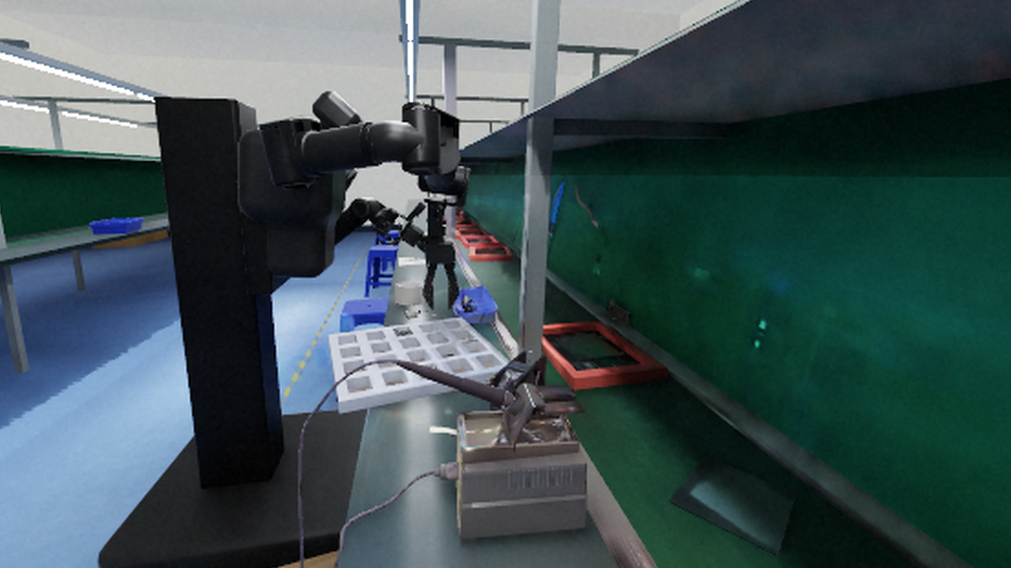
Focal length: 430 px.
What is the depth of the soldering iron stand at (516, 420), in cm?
58.2
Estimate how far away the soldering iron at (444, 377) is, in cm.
53.2
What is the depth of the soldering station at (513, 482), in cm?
50.7
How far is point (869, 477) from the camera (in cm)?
56.9
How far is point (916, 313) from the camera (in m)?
0.54
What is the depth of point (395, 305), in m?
1.39
